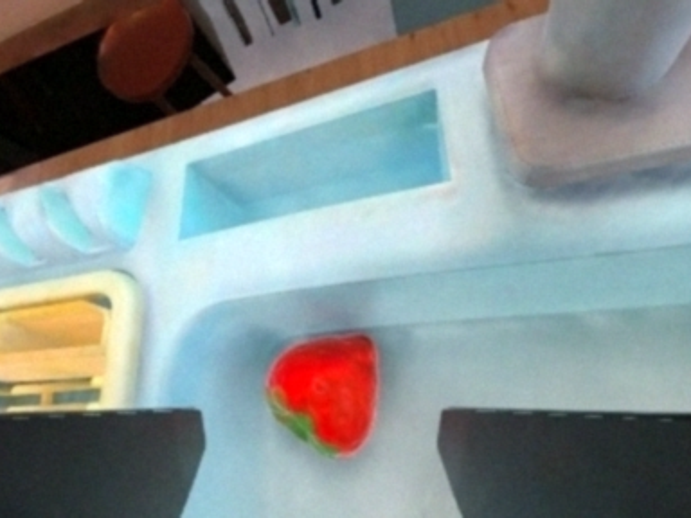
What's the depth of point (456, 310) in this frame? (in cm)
13.4 cm
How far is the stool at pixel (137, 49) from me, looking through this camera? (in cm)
84.8 cm
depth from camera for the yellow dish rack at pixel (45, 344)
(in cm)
14.8 cm
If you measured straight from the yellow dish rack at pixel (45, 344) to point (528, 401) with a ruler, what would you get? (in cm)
18.9 cm
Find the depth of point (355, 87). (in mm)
126 mm
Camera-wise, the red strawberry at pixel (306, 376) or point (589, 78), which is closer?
Point (589, 78)
